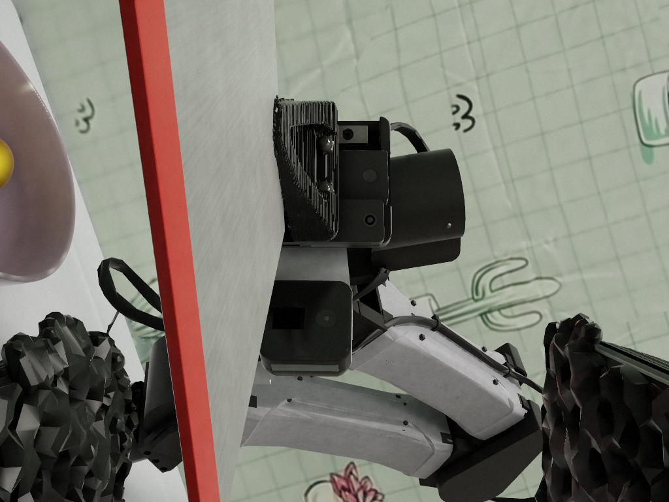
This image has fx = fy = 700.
**Question:** How far would I have to move to get from the thin rectangular panel at (217, 282) to pixel (274, 360) in a straight line?
A. 6.4 in
B. 11.4 in
**Answer:** A

**Question:** does the camera sit more than 30 in from pixel (289, 316)
A. No
B. Yes
**Answer:** A

**Question:** Please identify which of the thin rectangular panel at (217, 282) and pixel (74, 488) is nearest the camera.
A. pixel (74, 488)
B. the thin rectangular panel at (217, 282)
**Answer:** A

**Question:** What is the true 3D distance from pixel (289, 316) to pixel (317, 302)?
A. 0.5 in
B. 1.1 in
**Answer:** B

**Question:** What's the z-distance of pixel (274, 360) from the camera?
A. 28.1 in
B. 18.5 in
C. 12.2 in
**Answer:** C

**Question:** Is pixel (111, 472) at a shallower depth than pixel (317, 302)?
A. No
B. Yes
**Answer:** B

**Question:** How far does pixel (148, 380) lie from the point of view of this shot?
A. 21.2 in
B. 40.7 in
C. 78.3 in
D. 11.0 in
**Answer:** A

